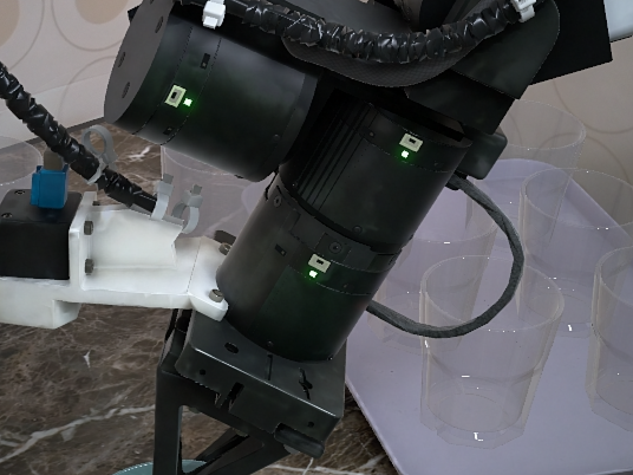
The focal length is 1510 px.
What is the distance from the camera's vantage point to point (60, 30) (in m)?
1.24

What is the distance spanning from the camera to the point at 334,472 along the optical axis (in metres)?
0.88

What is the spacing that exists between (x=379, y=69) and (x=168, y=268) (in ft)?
0.43

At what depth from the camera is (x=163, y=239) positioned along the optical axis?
0.58 meters

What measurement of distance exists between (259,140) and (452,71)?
0.232ft

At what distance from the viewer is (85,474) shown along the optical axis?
85.3 cm

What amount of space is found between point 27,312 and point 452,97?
0.618ft

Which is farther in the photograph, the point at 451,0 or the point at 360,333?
the point at 360,333

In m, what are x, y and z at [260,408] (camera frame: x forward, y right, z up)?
(0.557, -0.021, -0.063)

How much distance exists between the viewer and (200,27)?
51.1 cm

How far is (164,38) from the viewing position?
50.4cm

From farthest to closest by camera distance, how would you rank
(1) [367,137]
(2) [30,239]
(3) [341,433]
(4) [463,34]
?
(3) [341,433], (2) [30,239], (1) [367,137], (4) [463,34]

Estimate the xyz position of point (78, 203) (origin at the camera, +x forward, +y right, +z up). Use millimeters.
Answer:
(585, -92, 13)

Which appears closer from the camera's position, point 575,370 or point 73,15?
point 575,370

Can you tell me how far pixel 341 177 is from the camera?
54.3cm

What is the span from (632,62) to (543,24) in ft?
2.31

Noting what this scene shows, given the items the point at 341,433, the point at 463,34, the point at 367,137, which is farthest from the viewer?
the point at 341,433

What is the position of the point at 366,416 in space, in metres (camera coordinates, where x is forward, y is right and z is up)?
(0.897, 0.030, -0.106)

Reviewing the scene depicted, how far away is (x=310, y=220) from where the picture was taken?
1.812 feet

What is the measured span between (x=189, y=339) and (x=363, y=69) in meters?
0.12

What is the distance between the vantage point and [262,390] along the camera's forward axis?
553 mm

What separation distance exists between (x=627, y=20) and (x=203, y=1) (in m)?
0.15

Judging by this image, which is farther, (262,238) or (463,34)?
(262,238)
